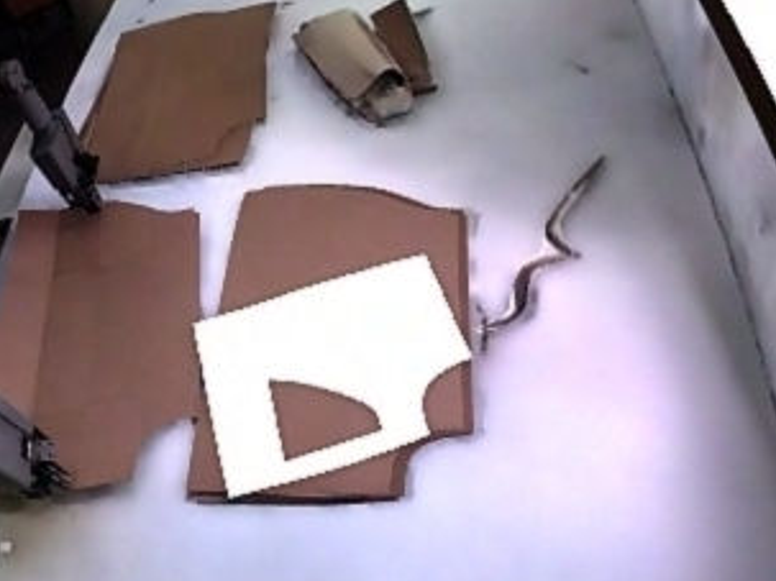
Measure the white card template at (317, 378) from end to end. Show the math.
Real span ≈ 37.1 cm
Edges: (210, 412), (460, 335)
Span in pixels = √((460 - 210)² + (412 - 335)²) = 262 px
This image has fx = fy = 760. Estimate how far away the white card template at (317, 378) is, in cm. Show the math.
Distance from the camera = focal length × real span / span in pixels = 760 × 37.1 / 262 = 107.6 cm
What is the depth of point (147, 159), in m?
1.288
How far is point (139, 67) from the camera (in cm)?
146.6
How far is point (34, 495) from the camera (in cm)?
87.3
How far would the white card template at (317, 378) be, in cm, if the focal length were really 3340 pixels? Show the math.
Distance from the camera = focal length × real span / span in pixels = 3340 × 37.1 / 262 = 473.0 cm
